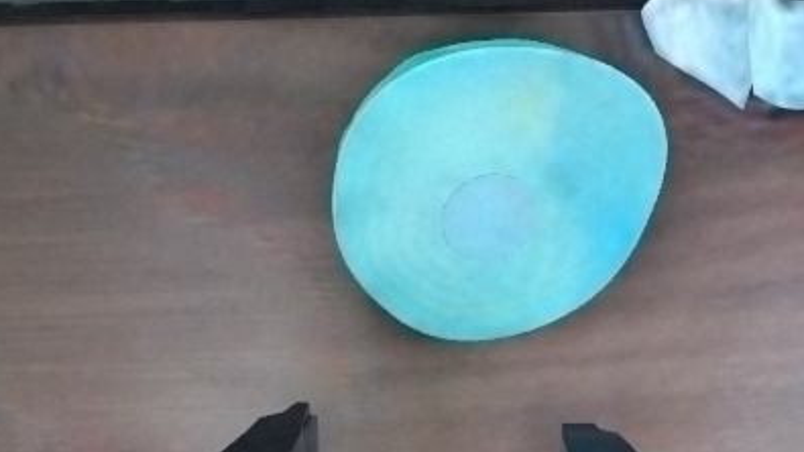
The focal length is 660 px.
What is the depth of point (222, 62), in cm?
13.8
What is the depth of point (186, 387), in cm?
16.6
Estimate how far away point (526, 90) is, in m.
0.106
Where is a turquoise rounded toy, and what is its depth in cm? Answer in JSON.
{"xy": [440, 182], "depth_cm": 11.3}
